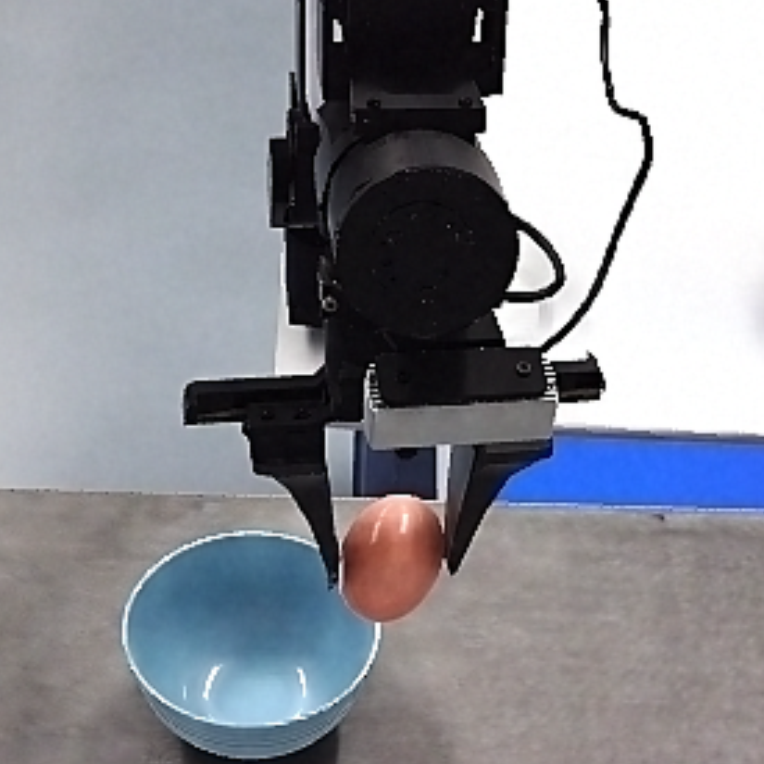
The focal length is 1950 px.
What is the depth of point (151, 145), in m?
2.475
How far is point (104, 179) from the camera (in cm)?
242.5
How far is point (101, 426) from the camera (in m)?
2.133
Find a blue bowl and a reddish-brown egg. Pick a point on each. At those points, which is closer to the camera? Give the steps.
Blue bowl: pixel (262, 609), depth ~ 95.0 cm
Reddish-brown egg: pixel (376, 559), depth ~ 80.3 cm
Depths: 80.3 < 95.0
Closer: reddish-brown egg
